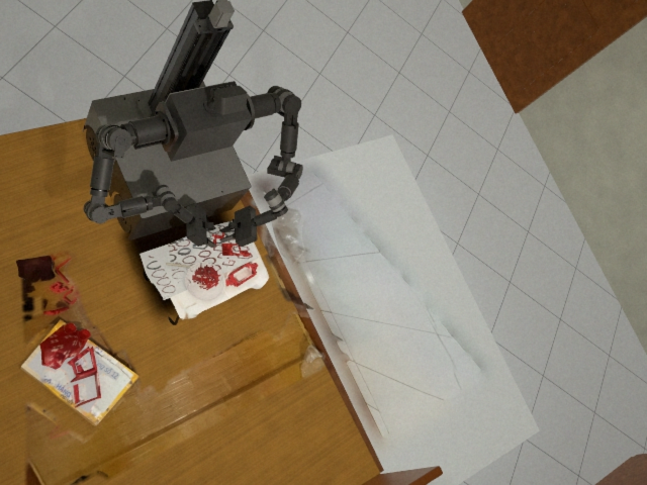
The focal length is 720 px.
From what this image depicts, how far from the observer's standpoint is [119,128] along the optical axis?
259.2cm

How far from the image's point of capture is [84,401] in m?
2.87

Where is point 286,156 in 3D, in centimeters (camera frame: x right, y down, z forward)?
(-16.0, -37.4, 309.8)

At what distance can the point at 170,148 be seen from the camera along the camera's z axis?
109.18 inches

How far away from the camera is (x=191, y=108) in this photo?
2.73 m

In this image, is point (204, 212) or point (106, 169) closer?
point (106, 169)

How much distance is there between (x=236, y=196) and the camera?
10.845 ft

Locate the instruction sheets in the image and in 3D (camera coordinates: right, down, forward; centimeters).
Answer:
[186,250], at (-59.6, 3.3, 311.4)

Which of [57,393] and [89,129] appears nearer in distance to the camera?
[57,393]

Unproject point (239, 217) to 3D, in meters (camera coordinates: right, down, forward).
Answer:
(-0.360, -0.105, 3.050)

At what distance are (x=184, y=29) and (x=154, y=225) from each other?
2.929ft

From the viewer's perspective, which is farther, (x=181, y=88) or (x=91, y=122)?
(x=91, y=122)

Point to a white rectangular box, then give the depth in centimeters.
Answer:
[109,378], 298.6 centimeters

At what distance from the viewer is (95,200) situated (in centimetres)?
272.5

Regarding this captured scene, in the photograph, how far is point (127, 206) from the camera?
2716mm

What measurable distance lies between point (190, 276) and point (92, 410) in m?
0.67

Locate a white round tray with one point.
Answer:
(213,292)

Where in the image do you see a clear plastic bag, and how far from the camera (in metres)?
[290, 248], 4.006 metres

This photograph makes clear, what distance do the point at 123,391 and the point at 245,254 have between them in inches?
30.79

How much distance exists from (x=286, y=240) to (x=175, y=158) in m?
1.22

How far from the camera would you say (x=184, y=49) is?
104.96 inches
